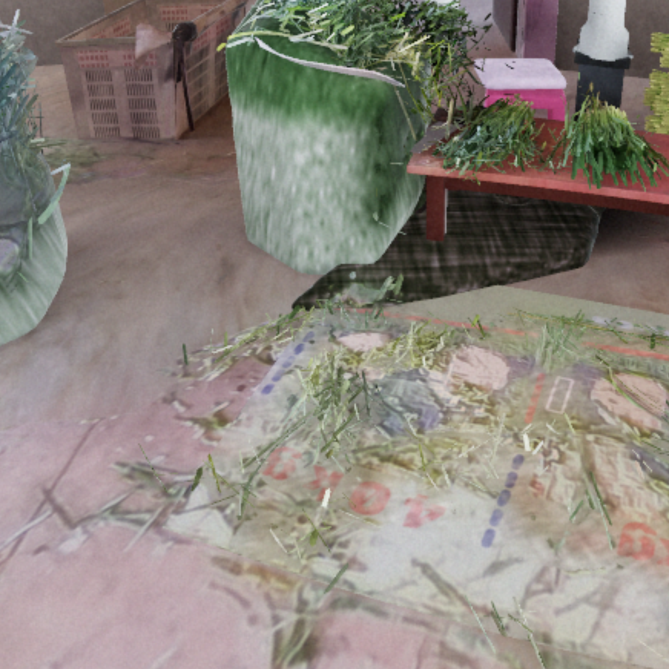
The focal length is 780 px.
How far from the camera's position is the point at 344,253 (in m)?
1.692

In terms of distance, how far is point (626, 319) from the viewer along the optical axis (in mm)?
1524

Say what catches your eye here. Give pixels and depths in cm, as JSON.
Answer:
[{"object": "plastic crate", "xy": [172, 82], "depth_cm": 235.6}]

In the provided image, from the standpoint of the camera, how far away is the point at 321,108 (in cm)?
150.1

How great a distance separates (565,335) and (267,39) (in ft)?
2.756

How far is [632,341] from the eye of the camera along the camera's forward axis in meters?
1.466

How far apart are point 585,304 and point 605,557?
0.661 meters

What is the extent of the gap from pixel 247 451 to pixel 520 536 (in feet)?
1.555

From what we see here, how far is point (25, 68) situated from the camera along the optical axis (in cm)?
153.6

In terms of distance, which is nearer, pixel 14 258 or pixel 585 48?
pixel 14 258

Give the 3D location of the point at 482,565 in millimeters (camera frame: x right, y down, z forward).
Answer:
(208, 333, 1079)

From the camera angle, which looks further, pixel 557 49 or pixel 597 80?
pixel 557 49

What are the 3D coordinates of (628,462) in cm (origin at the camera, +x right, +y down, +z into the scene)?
(47.9, 21.2, 121.0)

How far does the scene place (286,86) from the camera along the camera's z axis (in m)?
1.498

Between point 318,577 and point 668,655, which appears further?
point 318,577

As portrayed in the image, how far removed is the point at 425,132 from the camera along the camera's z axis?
1734mm

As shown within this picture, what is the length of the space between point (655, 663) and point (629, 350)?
2.265 feet

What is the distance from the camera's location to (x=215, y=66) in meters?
2.645
